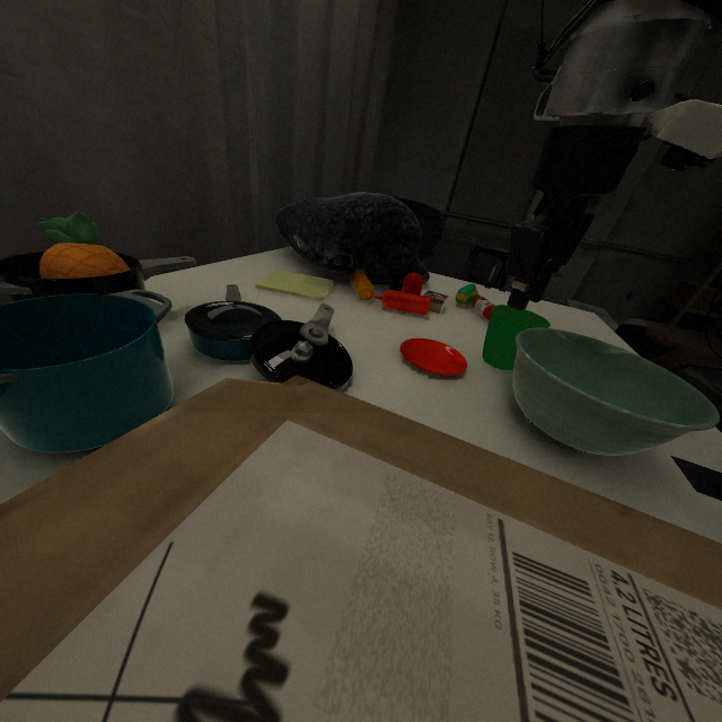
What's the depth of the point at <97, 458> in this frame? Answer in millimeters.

about 86 mm

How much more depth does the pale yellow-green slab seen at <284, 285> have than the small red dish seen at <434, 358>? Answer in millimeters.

about 141 mm

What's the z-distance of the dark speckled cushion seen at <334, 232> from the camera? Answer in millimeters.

about 555 mm

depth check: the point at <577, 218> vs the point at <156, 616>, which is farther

the point at <577, 218>

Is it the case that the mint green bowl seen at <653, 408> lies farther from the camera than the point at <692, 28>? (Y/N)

Y

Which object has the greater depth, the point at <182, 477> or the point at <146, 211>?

the point at <146, 211>

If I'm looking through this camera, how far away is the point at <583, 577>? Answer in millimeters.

about 84 mm

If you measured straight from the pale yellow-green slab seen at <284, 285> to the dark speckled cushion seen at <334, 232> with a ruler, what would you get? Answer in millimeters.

about 144 mm

